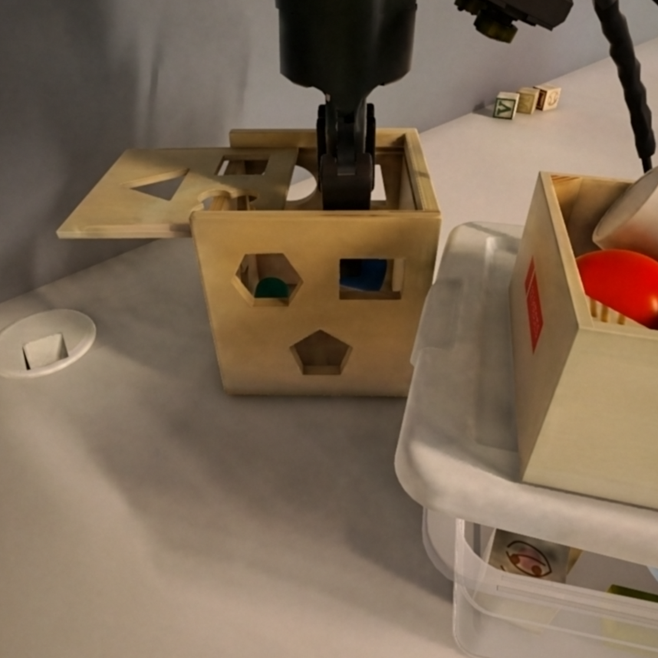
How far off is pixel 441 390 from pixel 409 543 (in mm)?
128

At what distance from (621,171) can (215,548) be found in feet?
2.167

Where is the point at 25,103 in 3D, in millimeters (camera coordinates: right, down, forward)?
(-237, -176, 415)

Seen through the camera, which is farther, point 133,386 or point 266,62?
point 266,62

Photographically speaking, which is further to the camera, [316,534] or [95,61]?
[95,61]

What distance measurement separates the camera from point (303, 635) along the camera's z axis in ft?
0.831

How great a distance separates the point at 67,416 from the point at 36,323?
0.120 metres

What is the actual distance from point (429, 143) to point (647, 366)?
0.674m

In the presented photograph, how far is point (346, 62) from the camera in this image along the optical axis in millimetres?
271

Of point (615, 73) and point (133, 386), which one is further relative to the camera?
point (615, 73)

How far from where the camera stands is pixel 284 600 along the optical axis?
10.48 inches

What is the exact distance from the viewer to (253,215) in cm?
29.2

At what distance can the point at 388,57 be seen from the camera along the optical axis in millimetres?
276

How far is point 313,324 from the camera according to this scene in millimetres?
336

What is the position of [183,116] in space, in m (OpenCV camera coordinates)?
(-0.140, -0.204, 0.512)

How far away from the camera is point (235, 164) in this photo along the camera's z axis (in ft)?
1.272

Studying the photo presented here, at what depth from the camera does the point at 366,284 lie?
15.11 inches
